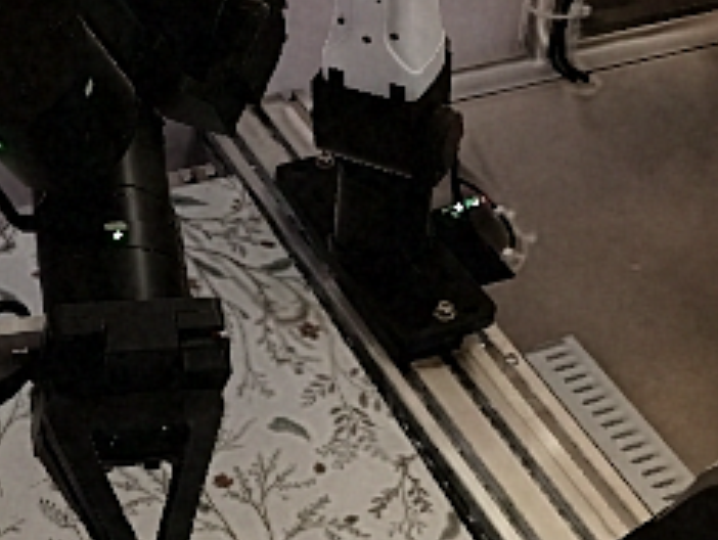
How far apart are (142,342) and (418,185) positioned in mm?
469

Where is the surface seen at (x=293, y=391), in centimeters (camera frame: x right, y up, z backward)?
(-4.1, -7.5, -99.5)

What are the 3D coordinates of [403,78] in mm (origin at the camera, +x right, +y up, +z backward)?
(25, 110, -943)

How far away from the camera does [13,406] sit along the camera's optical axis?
3.184ft

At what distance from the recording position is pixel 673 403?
1.008 m

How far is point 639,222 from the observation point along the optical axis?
1.157 m

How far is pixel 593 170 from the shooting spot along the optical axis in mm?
1206

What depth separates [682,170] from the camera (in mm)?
1212

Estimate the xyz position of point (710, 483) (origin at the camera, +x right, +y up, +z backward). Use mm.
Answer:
(85, -52, -395)

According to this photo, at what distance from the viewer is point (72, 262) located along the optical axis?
621 mm

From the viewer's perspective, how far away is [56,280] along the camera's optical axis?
2.044 feet

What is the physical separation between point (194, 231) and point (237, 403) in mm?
177

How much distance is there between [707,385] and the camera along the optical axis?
1.024m

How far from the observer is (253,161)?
3.941ft
